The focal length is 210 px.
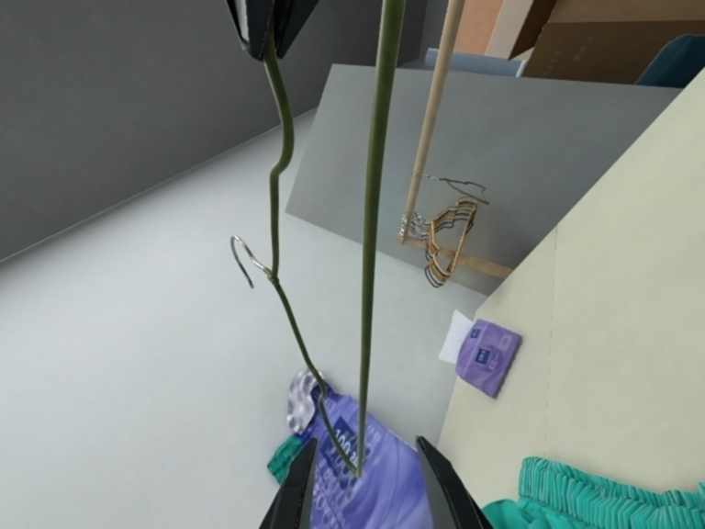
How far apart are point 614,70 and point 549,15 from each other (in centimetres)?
30.4

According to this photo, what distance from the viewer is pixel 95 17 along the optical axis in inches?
38.42

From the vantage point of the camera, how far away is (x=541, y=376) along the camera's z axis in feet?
0.910

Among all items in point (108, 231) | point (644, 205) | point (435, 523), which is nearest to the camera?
point (435, 523)

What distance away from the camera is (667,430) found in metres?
0.139

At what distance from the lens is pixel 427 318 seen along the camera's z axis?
741 mm

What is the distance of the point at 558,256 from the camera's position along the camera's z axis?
14.54 inches

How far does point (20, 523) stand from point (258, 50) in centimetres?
107.5

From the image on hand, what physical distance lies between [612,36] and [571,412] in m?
1.183

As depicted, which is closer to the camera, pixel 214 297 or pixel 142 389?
pixel 142 389

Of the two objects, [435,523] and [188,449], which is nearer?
[435,523]

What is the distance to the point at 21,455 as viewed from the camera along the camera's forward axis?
1.821 feet

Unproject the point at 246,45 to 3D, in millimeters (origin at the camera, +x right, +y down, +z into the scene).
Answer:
(-32, -65, 62)

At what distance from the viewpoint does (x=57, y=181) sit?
3.492 feet

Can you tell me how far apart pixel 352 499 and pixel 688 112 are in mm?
728

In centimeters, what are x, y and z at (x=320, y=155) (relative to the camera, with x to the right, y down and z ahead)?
(-16.2, -55.7, 106.4)

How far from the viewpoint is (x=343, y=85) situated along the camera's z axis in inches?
39.84
